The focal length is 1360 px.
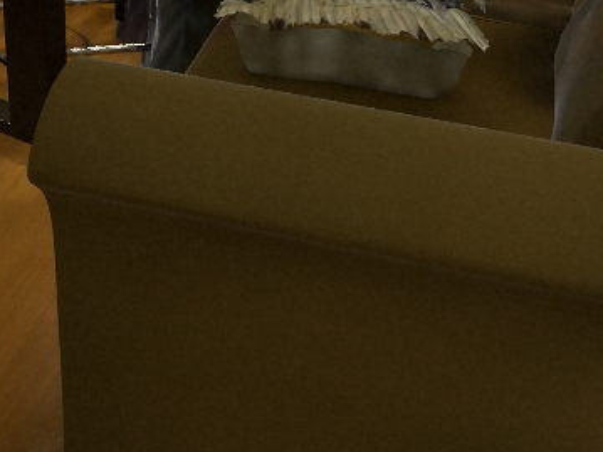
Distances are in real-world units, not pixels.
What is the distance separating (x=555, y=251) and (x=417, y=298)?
209mm

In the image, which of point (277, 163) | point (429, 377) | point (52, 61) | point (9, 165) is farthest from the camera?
point (9, 165)

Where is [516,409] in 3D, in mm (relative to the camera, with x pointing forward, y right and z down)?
(1724, 270, 230)

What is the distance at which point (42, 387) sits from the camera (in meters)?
2.209

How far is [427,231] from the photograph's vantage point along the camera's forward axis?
1553mm

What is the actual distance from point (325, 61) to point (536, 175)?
0.630 metres

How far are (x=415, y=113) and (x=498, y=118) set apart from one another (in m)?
0.125

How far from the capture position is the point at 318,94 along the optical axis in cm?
210.8

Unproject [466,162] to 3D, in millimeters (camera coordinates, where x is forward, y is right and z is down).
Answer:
(1576, 190, -74)

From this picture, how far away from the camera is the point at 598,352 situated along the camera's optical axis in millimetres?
1642

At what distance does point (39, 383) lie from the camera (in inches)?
87.23

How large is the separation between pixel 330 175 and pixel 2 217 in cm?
118.6

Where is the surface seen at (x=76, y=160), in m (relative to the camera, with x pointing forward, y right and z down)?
(1.635, -0.271, -0.079)

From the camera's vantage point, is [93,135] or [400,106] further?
[400,106]

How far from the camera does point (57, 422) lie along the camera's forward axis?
214.3 cm

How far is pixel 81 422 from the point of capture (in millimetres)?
1950

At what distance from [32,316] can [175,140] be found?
843mm

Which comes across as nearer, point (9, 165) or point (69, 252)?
point (69, 252)

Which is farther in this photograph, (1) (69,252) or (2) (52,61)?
(2) (52,61)

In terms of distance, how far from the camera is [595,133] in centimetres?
171.7

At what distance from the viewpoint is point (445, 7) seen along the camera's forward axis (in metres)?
2.128

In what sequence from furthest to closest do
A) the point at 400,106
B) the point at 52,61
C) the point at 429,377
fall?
the point at 52,61 > the point at 400,106 > the point at 429,377

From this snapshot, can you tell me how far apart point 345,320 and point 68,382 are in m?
0.443
